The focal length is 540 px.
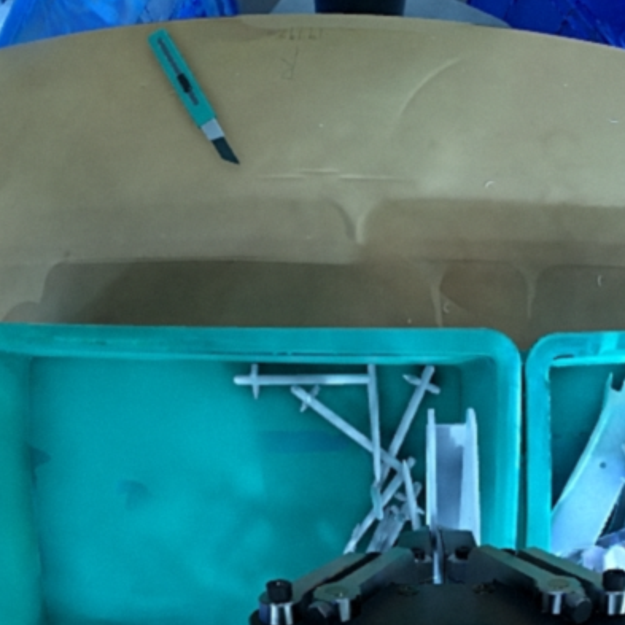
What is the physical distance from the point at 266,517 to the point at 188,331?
14.2 centimetres

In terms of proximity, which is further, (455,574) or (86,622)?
(86,622)

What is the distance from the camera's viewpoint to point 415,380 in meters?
0.32

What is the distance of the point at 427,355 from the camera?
0.26 m

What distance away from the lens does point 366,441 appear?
1.042ft

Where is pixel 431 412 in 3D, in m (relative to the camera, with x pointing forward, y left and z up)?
(0.222, -0.051, -0.043)

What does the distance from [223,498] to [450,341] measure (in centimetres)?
18.6

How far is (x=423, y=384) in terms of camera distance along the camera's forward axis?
1.060 feet

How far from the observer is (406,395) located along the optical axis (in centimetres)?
33.6

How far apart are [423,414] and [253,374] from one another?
111 mm

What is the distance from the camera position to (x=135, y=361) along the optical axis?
35.2cm

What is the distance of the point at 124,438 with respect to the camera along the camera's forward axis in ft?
1.14

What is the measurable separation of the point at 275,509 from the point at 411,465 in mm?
94

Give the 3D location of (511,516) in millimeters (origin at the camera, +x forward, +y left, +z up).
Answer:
(250, -101, -107)

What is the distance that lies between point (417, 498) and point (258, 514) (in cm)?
10.5

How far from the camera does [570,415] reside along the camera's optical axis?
0.33 meters

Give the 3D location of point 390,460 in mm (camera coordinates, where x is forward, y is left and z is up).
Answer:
(314, -46, -90)

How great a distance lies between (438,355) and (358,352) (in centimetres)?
4.0

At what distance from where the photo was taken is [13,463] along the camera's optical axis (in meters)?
0.33
